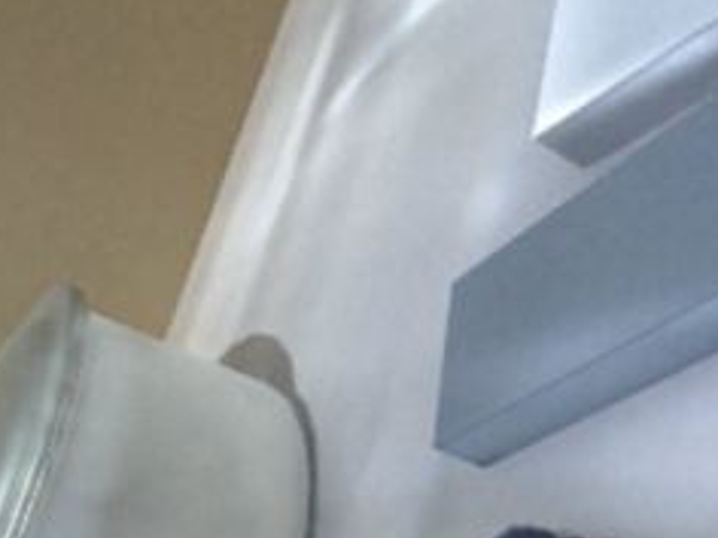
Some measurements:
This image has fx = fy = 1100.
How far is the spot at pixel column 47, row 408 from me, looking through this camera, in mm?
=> approximately 311 millimetres
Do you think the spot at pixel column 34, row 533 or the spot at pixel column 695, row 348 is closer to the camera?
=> the spot at pixel column 695, row 348
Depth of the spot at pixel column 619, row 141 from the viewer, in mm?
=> approximately 279 millimetres
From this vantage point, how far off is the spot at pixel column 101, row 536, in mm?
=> approximately 306 millimetres
